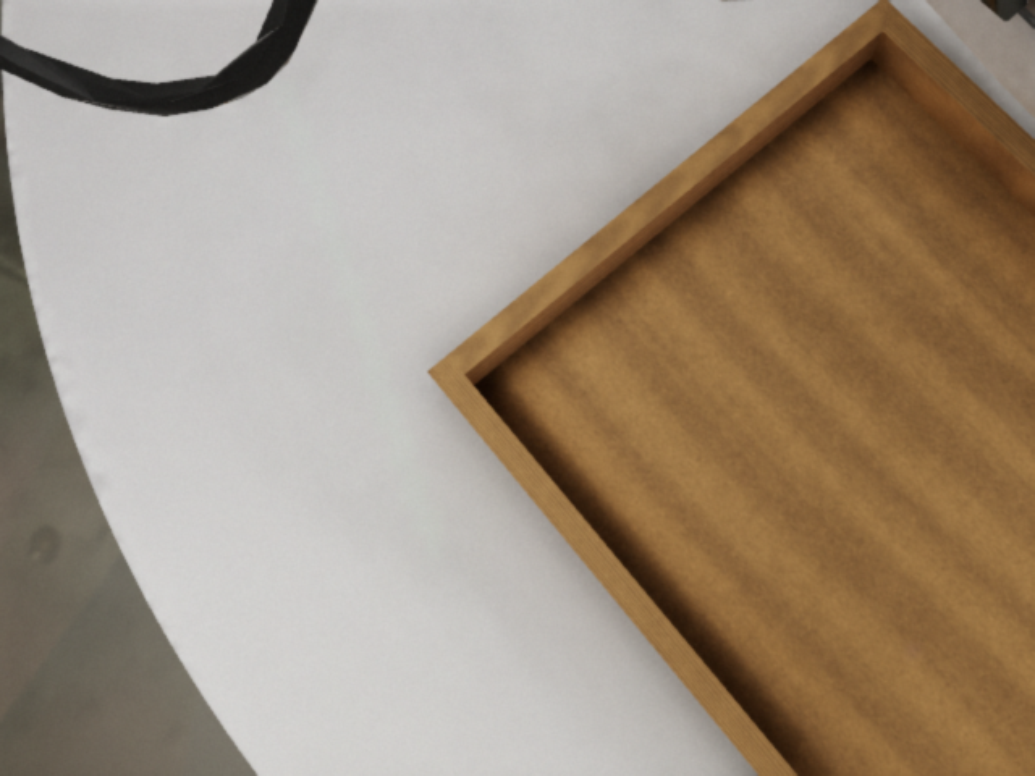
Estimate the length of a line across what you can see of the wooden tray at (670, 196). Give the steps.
True size ≈ 17.2 cm
Edge pixels: (459, 371), (897, 11)
Apparent size = √((897 - 459)² + (371 - 11)²) = 567 px
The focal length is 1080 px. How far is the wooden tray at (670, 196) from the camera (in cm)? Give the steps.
Depth = focal length × true size / apparent size = 1080 × 17.2 / 567 = 32.8 cm
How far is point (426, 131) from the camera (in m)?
0.364
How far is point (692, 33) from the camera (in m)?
0.361
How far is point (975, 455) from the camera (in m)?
0.317
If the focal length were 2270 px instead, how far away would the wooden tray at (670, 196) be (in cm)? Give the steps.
Depth = focal length × true size / apparent size = 2270 × 17.2 / 567 = 68.9 cm
